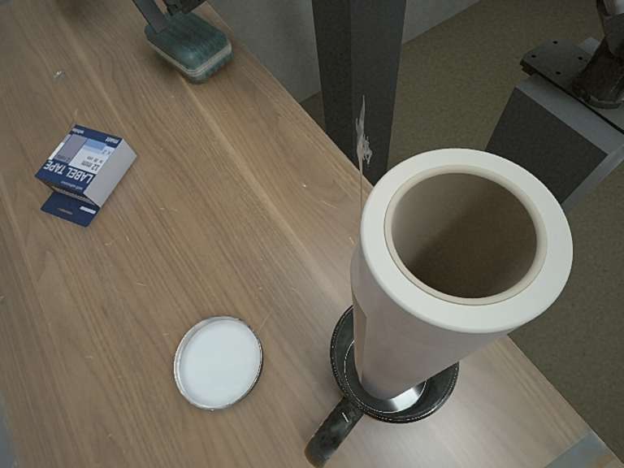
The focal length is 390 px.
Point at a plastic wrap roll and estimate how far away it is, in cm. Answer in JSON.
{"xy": [455, 262], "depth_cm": 13.6}
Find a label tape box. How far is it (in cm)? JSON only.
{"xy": [101, 162], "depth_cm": 47.5}
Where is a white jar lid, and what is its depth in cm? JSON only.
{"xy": [232, 351], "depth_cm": 39.4}
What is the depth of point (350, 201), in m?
0.457
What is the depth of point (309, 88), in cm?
165.7
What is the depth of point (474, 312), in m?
0.079
